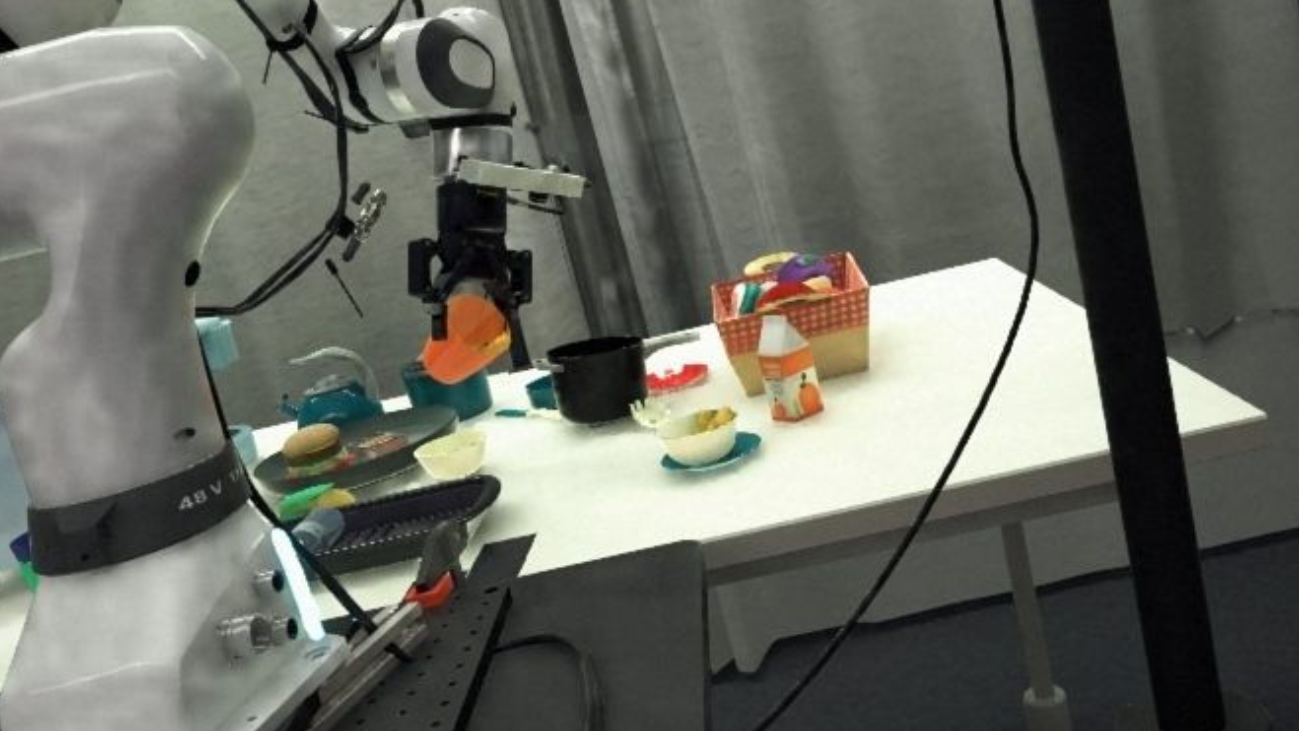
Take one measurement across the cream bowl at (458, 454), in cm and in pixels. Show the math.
Physical size: about 7.0 cm
Edges: (423, 466), (486, 446)
Apparent size = sqrt((486 - 423)^2 + (466 - 446)^2) = 66 px
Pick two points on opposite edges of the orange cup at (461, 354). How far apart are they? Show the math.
Physical size: about 9.9 cm
Edges: (444, 384), (490, 303)
Apparent size = sqrt((490 - 444)^2 + (384 - 303)^2) = 93 px
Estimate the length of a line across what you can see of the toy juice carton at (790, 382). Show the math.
Physical size: about 11.0 cm
Edges: (775, 315), (800, 421)
Apparent size = sqrt((800 - 775)^2 + (421 - 315)^2) = 109 px
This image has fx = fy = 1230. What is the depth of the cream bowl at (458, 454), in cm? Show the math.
Depth = focal length * physical size / apparent size = 1230 * 7.0 / 66 = 130.5 cm
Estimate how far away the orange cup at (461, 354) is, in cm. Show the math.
Depth = focal length * physical size / apparent size = 1230 * 9.9 / 93 = 130.9 cm
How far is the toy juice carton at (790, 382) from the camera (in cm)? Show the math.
Depth = focal length * physical size / apparent size = 1230 * 11.0 / 109 = 124.1 cm
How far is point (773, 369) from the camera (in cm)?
124.1
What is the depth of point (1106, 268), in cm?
47.9
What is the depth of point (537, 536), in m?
1.090
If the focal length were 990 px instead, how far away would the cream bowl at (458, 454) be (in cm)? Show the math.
Depth = focal length * physical size / apparent size = 990 * 7.0 / 66 = 105.0 cm
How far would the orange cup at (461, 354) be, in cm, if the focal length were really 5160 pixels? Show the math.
Depth = focal length * physical size / apparent size = 5160 * 9.9 / 93 = 549.3 cm
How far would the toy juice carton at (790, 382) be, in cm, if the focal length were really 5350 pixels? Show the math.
Depth = focal length * physical size / apparent size = 5350 * 11.0 / 109 = 539.9 cm
